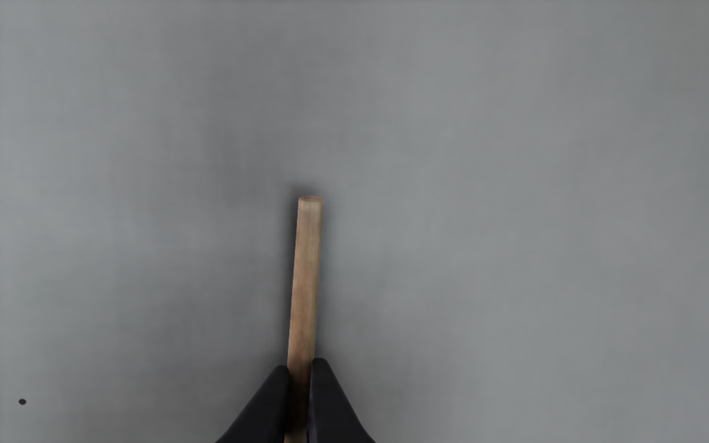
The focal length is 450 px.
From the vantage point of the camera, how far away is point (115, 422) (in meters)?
0.116

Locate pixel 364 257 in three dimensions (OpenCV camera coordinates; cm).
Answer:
(0.2, 0.9, 10.9)

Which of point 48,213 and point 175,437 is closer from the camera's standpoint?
point 48,213

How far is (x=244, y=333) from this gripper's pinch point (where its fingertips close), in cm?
1.9

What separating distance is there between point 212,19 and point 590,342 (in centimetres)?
12.5

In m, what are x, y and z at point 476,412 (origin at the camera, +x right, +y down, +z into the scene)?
(0.035, 0.054, 0.127)

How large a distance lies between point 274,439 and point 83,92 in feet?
0.255

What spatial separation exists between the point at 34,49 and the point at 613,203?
0.134 m

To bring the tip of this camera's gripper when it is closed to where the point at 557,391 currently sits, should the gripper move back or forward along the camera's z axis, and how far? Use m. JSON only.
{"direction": "forward", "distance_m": 0.023}

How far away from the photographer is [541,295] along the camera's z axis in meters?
0.118

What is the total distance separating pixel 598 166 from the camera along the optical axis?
0.109m

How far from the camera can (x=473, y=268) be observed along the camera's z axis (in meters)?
0.114

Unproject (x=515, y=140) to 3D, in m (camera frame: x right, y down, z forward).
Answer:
(0.038, -0.019, 0.105)

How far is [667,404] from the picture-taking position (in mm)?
135

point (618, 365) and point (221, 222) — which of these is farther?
point (618, 365)

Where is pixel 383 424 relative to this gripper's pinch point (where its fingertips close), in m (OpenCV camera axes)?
(0.021, 0.019, 0.020)

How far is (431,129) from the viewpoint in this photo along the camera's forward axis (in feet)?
0.334

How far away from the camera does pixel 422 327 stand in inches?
4.61

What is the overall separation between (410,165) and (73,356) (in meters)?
0.094

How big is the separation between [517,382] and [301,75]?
10.1cm

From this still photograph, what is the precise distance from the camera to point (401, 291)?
11.3cm

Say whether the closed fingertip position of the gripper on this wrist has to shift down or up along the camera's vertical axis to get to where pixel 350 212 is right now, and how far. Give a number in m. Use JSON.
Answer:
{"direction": "up", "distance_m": 0.040}

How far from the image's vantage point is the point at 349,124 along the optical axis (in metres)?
0.100

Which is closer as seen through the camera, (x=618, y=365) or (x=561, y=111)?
(x=561, y=111)
